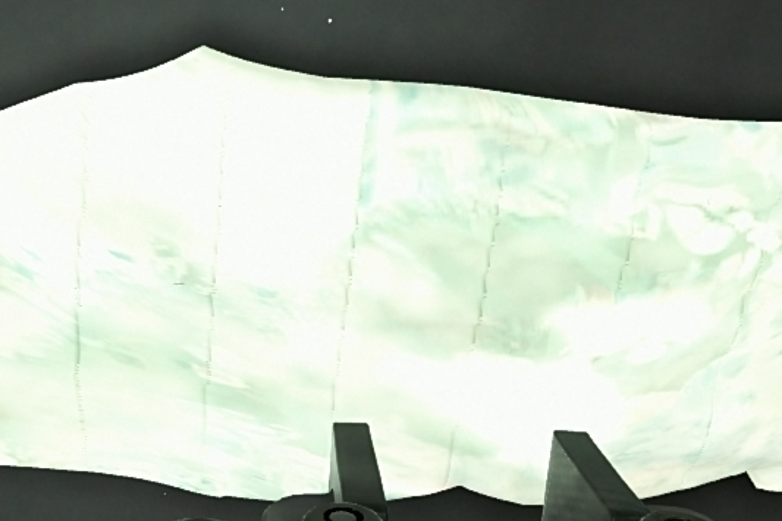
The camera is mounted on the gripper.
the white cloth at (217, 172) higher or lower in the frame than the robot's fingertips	higher
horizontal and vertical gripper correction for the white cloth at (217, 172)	51 mm to the left, 50 mm up
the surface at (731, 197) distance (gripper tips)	119 mm
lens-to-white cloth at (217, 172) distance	225 mm
